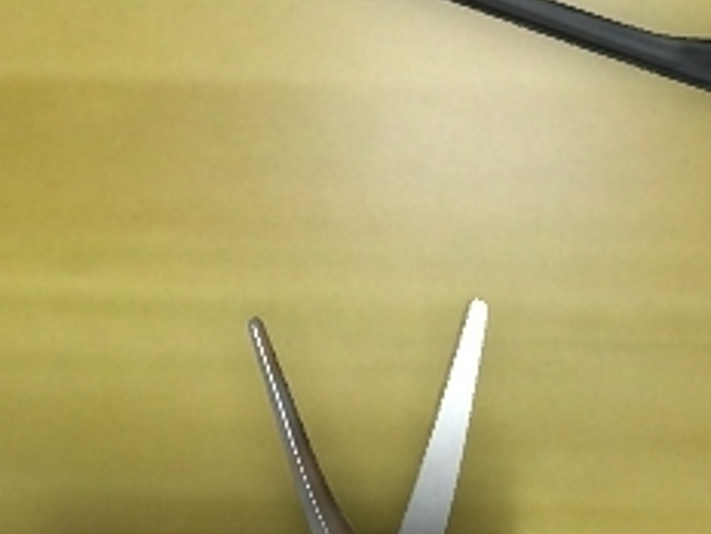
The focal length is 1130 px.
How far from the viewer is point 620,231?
8.73 inches

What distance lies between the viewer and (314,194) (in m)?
0.220

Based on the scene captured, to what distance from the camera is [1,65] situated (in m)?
0.215

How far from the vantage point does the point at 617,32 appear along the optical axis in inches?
8.25

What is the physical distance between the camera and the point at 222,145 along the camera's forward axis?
0.218 m

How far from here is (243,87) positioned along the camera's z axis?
0.216 meters

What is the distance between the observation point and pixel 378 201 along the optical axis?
0.220 metres

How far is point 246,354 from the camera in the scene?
0.226 m

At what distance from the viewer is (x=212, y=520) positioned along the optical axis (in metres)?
0.233
